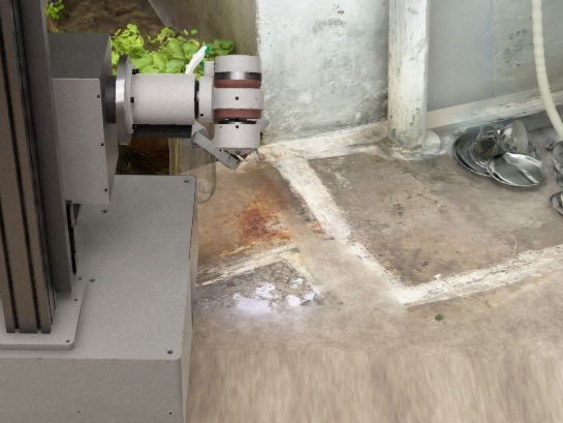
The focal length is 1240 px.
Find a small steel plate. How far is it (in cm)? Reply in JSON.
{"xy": [515, 164], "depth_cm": 336.8}
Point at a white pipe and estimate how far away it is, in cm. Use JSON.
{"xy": [405, 118], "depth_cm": 335.9}
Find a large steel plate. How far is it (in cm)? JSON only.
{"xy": [461, 142], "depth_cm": 347.8}
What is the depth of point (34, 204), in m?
2.072
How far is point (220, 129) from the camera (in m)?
2.257
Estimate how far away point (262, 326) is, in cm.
284.8
